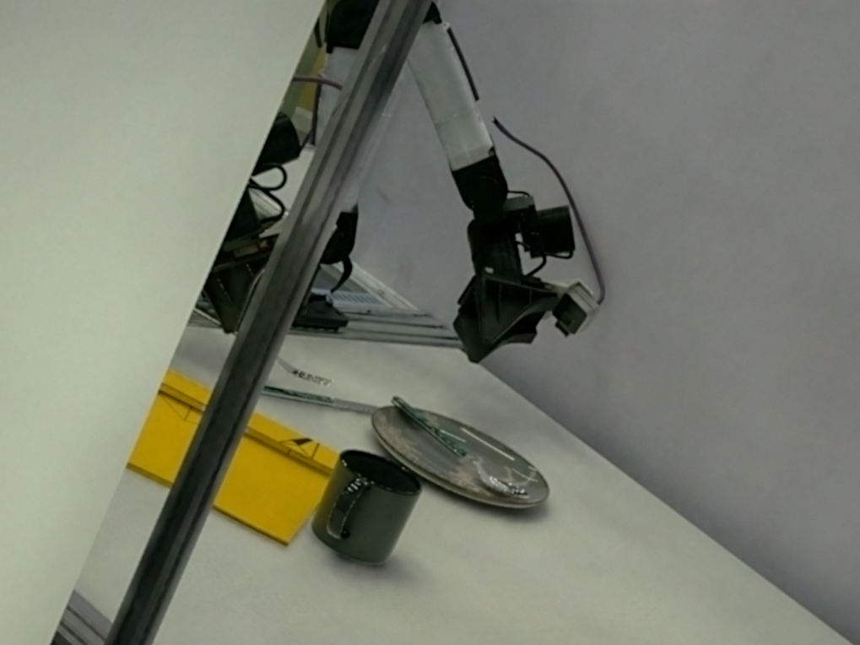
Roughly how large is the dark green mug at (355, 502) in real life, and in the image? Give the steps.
Real size ≈ 8.8 cm
Edge pixels: (325, 487), (404, 526)
Size in pixels = √((404 − 325)² + (526 − 487)²) = 88 px
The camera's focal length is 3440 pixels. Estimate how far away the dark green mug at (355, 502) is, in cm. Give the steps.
Depth = focal length × real size ÷ size in pixels = 3440 × 8.8 ÷ 88 = 344.0 cm
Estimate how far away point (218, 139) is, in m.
2.63
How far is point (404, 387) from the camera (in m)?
4.03
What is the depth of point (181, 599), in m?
3.18
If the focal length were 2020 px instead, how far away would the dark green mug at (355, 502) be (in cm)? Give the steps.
Depth = focal length × real size ÷ size in pixels = 2020 × 8.8 ÷ 88 = 202.0 cm
